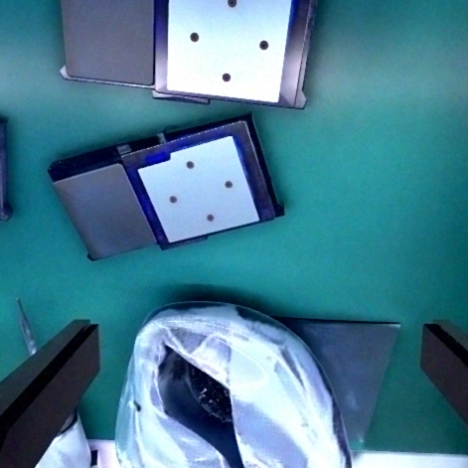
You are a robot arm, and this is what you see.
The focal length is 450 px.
1. Could you estimate how far the housing at (211, 168) is from the camera, in centimetres? Use a full sentence.
The housing at (211, 168) sits 23.8 centimetres from the camera.
2. check: width of the housing at (211, 168) < 3 centimetres? (yes/no)
No
3. Can u tell how long the housing at (211, 168) is
(in centimetres) Use a full sentence.
A ruler laid along the housing at (211, 168) would read about 11.8 centimetres.
